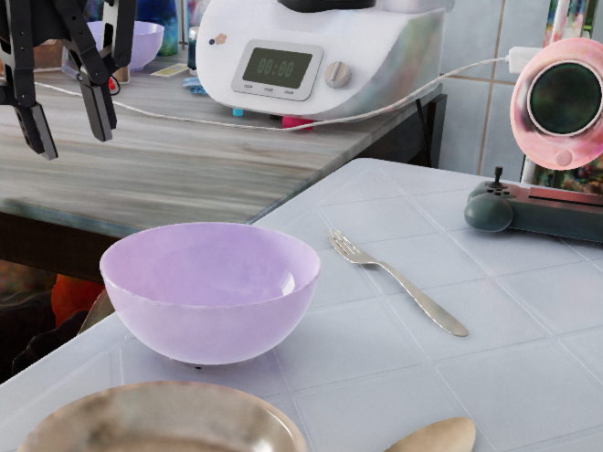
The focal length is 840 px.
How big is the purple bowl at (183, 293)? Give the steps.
Real size ≈ 13.3 cm
Edges: (108, 295), (313, 295)
Size in the image = 313 − 108 = 205 px
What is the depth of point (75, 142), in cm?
106.4
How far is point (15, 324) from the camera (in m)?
1.807
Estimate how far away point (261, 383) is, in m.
0.567
